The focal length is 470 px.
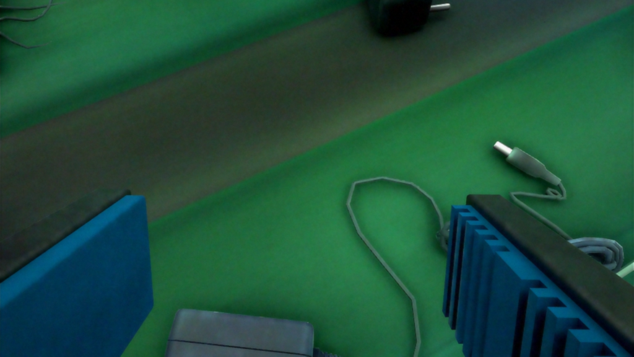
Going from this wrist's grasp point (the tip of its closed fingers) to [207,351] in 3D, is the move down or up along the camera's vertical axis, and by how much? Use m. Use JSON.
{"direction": "down", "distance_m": 0.059}

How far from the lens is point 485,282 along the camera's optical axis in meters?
0.063

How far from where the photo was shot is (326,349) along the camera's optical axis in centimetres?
22.9

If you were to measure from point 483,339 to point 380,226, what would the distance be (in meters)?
0.197

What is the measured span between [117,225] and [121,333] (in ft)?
0.054

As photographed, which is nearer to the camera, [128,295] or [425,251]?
[128,295]

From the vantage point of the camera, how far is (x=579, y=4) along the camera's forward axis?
1.152ft

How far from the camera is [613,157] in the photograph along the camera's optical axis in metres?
0.285

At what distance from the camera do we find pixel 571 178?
27.8 cm

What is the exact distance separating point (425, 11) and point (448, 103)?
6.8 centimetres

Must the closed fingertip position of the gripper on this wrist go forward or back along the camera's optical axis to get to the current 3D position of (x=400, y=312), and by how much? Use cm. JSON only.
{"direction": "forward", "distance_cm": 15.5}

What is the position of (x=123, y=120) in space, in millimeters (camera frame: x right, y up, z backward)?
(-122, 37, -295)

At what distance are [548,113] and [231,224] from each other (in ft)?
0.695

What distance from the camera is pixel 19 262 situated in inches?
2.03

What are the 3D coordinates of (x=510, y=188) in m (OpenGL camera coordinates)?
(0.113, -0.006, -0.274)

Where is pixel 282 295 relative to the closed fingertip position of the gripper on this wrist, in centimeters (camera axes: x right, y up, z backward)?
(-1.4, -4.7, -15.9)

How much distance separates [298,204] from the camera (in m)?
0.268

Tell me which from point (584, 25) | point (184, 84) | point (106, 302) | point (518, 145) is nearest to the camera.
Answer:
point (106, 302)

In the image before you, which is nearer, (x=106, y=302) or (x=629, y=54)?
(x=106, y=302)

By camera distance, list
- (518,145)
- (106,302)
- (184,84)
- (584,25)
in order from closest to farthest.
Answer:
(106,302) → (518,145) → (184,84) → (584,25)

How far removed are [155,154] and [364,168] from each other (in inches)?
4.98

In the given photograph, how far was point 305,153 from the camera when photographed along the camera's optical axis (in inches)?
11.21

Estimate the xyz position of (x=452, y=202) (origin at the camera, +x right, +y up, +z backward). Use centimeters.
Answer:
(7.8, -1.4, -26.9)

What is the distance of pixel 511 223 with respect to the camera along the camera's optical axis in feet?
0.217

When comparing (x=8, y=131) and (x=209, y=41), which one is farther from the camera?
(x=209, y=41)

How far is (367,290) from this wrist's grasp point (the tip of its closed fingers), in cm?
16.9
